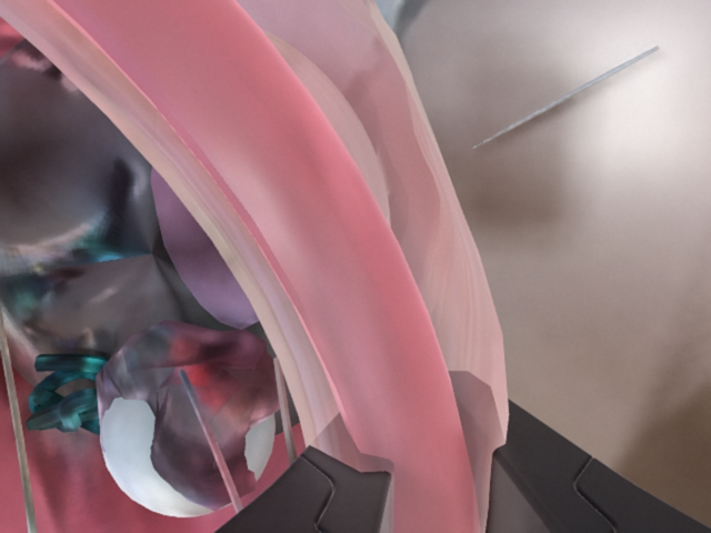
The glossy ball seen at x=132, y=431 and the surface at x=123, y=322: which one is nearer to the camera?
The glossy ball seen at x=132, y=431
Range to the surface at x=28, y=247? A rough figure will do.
Around 9 inches
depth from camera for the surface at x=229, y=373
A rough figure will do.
Around 8 inches
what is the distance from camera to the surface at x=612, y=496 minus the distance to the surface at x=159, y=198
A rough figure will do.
Around -6 inches
